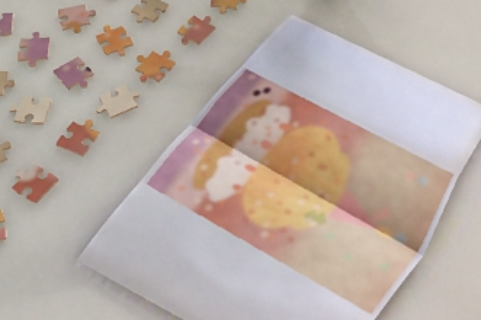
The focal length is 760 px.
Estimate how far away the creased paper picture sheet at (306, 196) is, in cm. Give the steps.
Actual size ~ 15.1 cm
Opposite edges: (185, 129), (419, 260)
Size in the image = sqrt((419 - 185)**2 + (260 - 129)**2) = 268 px
Distance from the camera = focal length * actual size / size in the image = 760 * 15.1 / 268 = 42.8 cm
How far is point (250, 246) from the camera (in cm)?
39.0
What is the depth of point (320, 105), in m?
0.448
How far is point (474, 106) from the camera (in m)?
0.454
